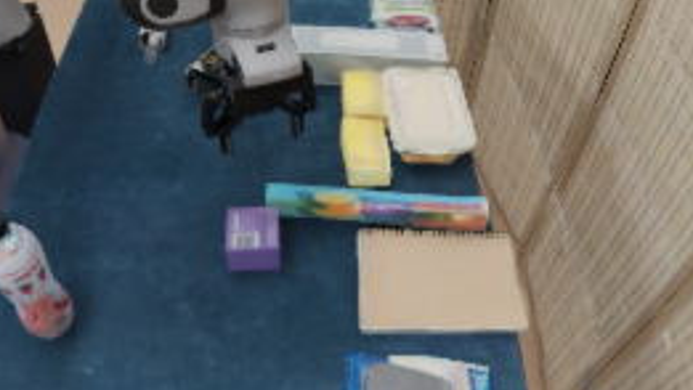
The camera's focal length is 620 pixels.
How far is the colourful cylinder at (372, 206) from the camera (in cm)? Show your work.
True span: about 29.5 cm
Endpoints: (266, 199), (487, 215)
Apparent span = sqrt((487 - 266)^2 + (215 - 199)^2) = 222 px
Depth = focal length * true span / apparent span = 620 * 29.5 / 222 = 82.4 cm
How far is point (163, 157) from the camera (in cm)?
92.3
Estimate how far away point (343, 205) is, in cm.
80.7
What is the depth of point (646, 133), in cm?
98.4
